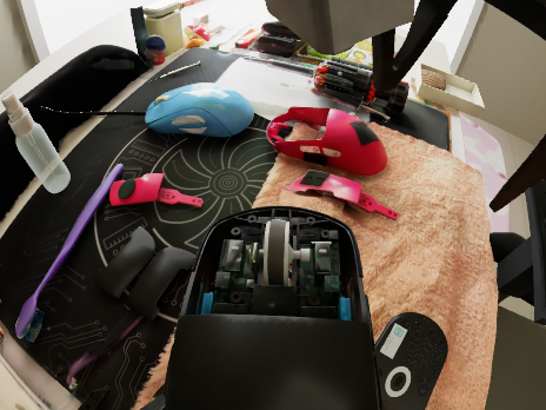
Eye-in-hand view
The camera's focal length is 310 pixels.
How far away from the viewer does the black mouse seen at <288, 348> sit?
6.8cm
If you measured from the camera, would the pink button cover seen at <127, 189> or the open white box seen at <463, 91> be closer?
the pink button cover
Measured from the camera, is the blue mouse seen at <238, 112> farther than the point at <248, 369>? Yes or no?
yes
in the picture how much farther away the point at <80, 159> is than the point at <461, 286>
7.1cm
